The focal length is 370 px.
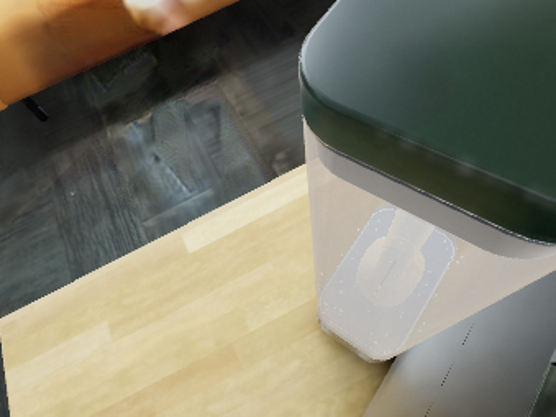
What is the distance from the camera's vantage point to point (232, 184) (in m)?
1.316

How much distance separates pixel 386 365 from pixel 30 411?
35.2 cm

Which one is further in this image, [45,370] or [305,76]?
[45,370]

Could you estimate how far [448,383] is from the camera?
0.473 feet

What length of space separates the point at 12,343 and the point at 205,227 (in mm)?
247

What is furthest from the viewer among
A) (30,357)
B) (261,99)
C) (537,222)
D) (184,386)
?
(261,99)

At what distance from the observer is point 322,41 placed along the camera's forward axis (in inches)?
3.42

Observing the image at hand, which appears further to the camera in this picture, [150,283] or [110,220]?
[110,220]

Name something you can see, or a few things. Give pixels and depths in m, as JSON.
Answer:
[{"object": "water tank", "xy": [425, 271], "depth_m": 0.114}]

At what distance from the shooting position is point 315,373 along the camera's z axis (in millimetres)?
338

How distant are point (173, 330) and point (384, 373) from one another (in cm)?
20.8

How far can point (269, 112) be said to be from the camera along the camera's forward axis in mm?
1448

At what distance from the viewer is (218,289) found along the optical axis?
38.3 cm

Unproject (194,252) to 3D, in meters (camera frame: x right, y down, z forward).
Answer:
(-0.097, 0.049, 0.405)

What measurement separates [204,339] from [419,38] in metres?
0.342

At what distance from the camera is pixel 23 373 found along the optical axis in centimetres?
36.2

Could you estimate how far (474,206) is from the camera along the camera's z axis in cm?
7.6

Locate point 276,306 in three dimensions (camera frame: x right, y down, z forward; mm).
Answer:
(-4, 99, 369)
